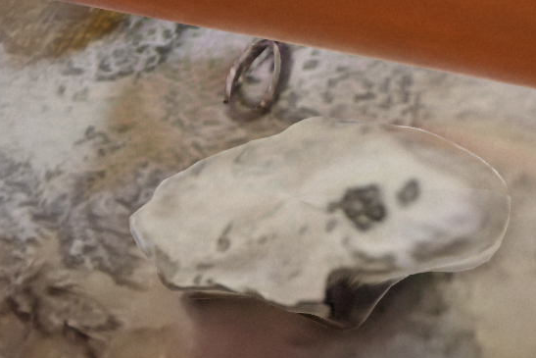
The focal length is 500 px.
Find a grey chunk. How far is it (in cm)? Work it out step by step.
Position in the image: (236, 231)
Endpoints: (166, 287), (486, 162)
Size in pixels = sqrt((486 - 166)**2 + (287 - 162)**2) = 344 px
Physical size ~ 19.8 cm
Depth = focal length * physical size / size in pixels = 500 * 19.8 / 344 = 28.8 cm
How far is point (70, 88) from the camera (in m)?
0.47
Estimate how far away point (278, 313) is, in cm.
33.7
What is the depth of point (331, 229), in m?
0.28
